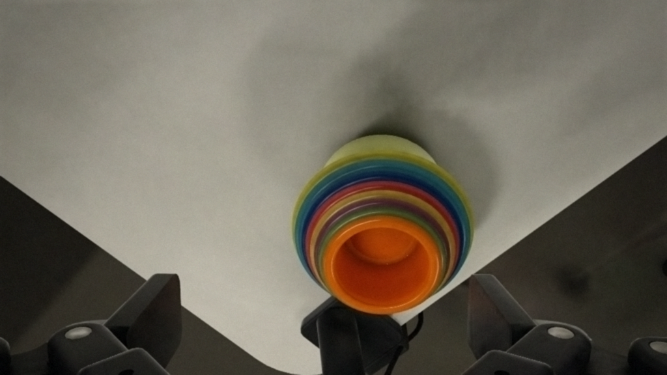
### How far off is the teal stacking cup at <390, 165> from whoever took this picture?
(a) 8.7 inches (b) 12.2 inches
a

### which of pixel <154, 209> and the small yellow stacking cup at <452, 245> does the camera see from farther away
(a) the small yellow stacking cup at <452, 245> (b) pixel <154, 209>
b

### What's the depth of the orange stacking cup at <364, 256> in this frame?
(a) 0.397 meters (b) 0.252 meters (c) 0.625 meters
b

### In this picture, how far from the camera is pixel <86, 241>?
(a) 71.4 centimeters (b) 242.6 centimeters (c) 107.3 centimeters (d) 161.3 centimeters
c

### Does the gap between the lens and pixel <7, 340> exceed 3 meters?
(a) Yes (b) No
b

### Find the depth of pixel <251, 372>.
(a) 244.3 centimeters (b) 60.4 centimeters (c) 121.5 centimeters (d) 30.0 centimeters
c

